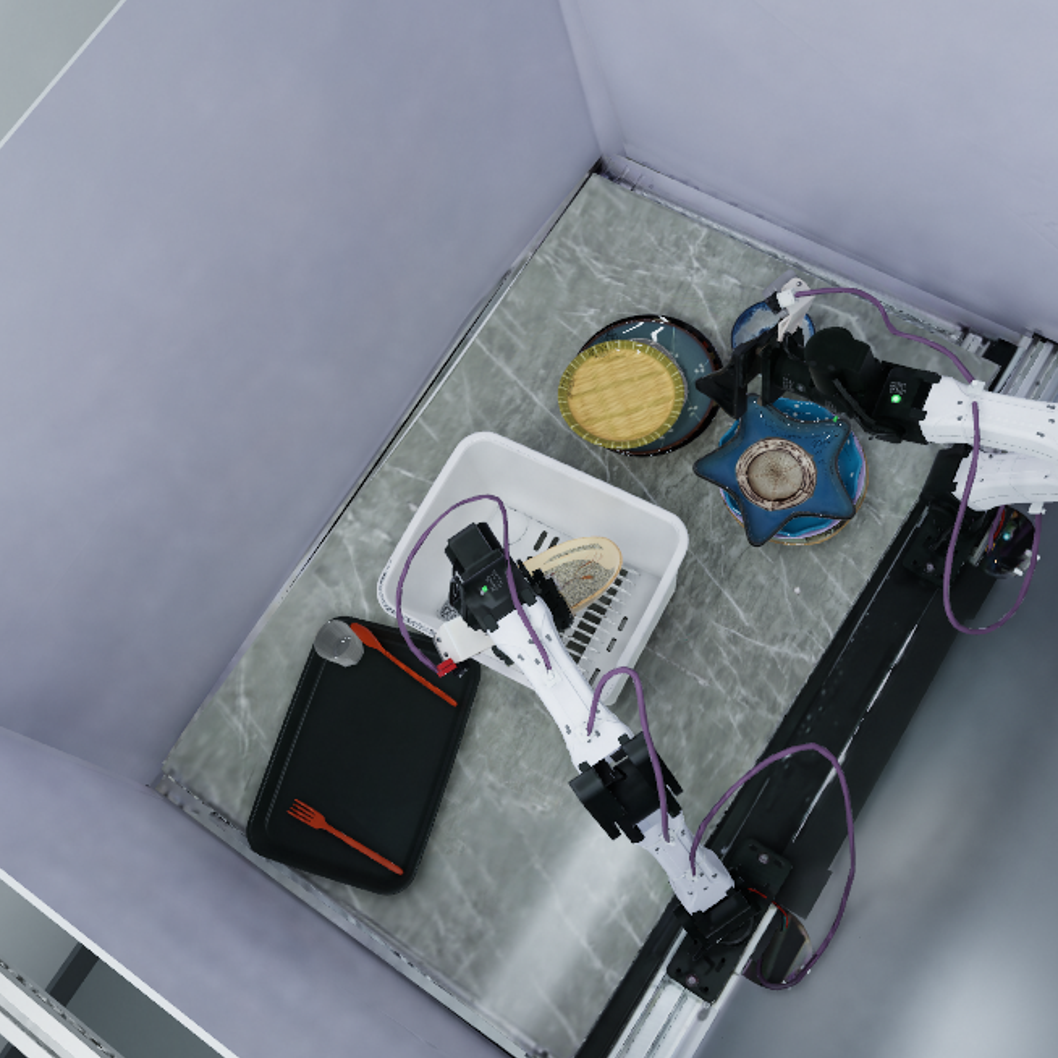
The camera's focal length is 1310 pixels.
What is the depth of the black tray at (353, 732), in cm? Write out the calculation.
Real size ≈ 25.6 cm
Opposite edges: (281, 726), (448, 782)
Size in pixels = √((448 - 281)² + (782 - 726)²) = 176 px
Distance = focal length × real size / size in pixels = 1310 × 25.6 / 176 = 190.5 cm
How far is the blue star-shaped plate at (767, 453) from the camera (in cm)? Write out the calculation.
Real size ≈ 19.2 cm
Opposite edges: (710, 483), (845, 442)
Size in pixels = √((845 - 710)² + (483 - 442)²) = 141 px
Distance = focal length × real size / size in pixels = 1310 × 19.2 / 141 = 178.4 cm
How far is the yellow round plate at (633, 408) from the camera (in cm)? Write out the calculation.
Real size ≈ 17.9 cm
Opposite edges: (558, 394), (683, 394)
Size in pixels = 683 - 558 = 125 px
Distance = focal length × real size / size in pixels = 1310 × 17.9 / 125 = 187.6 cm
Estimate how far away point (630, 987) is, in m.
1.661
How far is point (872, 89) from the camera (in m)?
1.611
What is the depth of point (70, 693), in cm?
162.0
